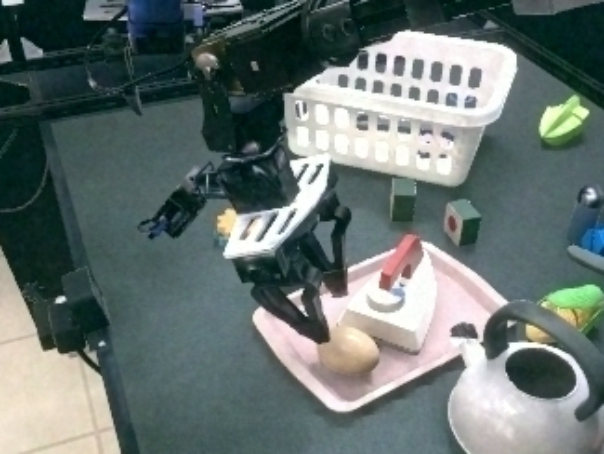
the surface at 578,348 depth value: 51.3 cm
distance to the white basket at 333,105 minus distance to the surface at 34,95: -21.4 cm
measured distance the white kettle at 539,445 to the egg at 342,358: 17.1 cm
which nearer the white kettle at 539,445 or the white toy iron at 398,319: the white kettle
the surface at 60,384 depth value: 163.2 cm
